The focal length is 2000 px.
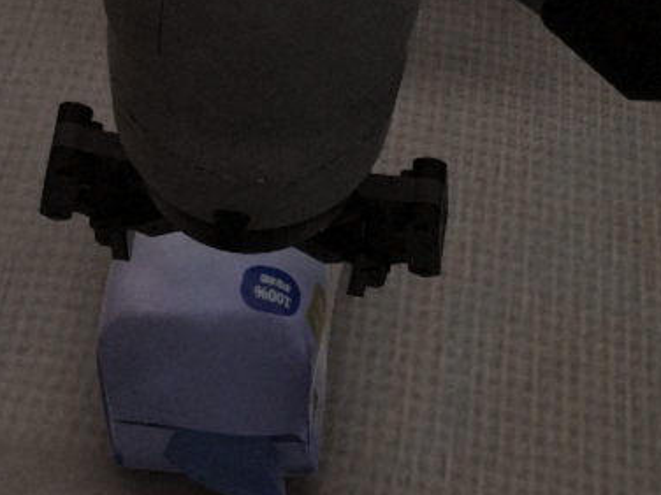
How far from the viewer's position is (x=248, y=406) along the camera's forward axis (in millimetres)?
902

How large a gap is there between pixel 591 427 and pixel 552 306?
0.275 feet

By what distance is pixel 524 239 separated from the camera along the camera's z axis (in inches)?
42.87

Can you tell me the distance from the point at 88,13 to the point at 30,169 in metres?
0.14

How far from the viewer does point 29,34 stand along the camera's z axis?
1.18m

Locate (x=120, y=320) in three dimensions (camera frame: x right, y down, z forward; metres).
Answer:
(-0.094, 0.033, 0.895)

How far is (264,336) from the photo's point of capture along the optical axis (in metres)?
0.89

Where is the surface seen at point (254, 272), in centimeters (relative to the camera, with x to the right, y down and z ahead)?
(-3.4, 1.1, 90.0)

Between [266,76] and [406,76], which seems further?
[406,76]

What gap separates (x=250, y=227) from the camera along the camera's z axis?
2.019 feet

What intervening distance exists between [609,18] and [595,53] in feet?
0.06

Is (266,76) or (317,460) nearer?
(266,76)

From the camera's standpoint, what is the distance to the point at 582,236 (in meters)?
1.09

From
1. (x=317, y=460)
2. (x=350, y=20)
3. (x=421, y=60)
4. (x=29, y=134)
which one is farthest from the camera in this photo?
(x=421, y=60)

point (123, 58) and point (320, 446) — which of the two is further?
point (320, 446)

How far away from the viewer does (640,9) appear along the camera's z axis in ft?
1.69

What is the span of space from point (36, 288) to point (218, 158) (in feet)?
1.59

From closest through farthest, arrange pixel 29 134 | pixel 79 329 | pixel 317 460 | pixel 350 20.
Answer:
pixel 350 20
pixel 317 460
pixel 79 329
pixel 29 134

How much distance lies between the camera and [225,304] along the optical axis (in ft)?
2.93

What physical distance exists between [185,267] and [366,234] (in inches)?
7.05

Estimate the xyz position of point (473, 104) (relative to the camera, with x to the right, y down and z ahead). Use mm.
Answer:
(84, -84, 1168)

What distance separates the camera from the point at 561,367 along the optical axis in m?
1.02

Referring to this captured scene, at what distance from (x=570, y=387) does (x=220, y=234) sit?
446mm
